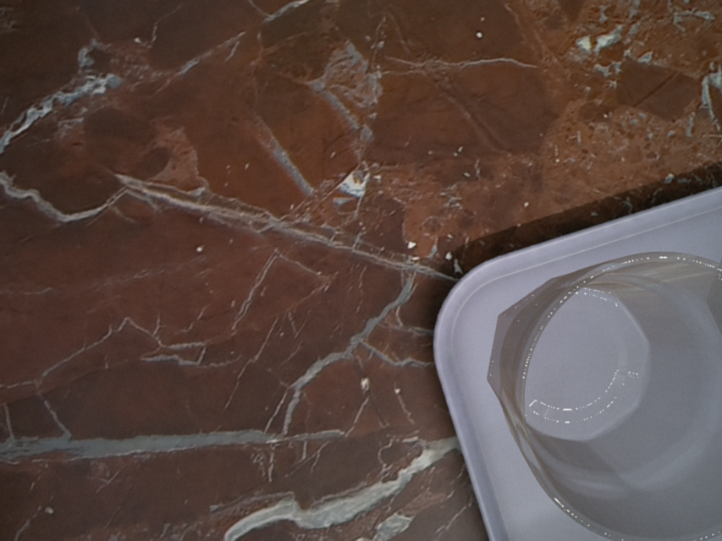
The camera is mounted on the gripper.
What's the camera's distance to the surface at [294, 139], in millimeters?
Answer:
Close to 308mm.
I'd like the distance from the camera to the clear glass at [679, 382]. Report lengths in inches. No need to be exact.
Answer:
The camera is 11in from the clear glass at [679, 382].
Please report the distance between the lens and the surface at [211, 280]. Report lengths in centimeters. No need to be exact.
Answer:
31cm from the camera.
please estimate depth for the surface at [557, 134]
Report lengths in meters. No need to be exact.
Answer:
Roughly 0.31m from the viewpoint.
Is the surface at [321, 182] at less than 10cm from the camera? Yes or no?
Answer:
No.
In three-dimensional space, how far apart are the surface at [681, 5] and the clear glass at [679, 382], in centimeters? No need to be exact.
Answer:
That's roughly 15cm.
